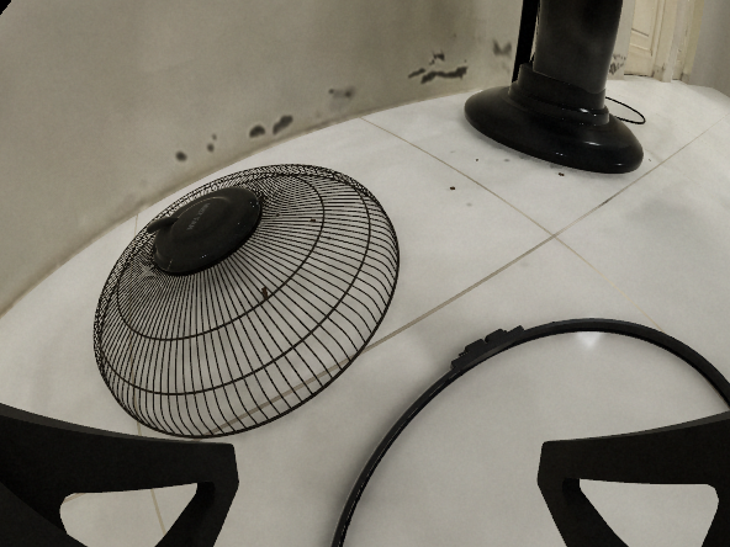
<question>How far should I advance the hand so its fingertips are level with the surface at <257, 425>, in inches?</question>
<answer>4.2 in</answer>
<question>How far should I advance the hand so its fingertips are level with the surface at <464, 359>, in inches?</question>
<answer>4.3 in</answer>
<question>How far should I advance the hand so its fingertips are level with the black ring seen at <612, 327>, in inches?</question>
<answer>4.7 in</answer>
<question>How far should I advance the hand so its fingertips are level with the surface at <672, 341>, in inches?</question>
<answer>3.8 in</answer>
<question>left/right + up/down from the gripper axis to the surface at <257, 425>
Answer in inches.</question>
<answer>left 3.2 in, down 1.1 in</answer>
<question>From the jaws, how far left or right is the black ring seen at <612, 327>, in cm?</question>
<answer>right 17.1 cm</answer>
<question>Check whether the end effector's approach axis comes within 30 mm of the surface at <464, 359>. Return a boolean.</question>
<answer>false</answer>
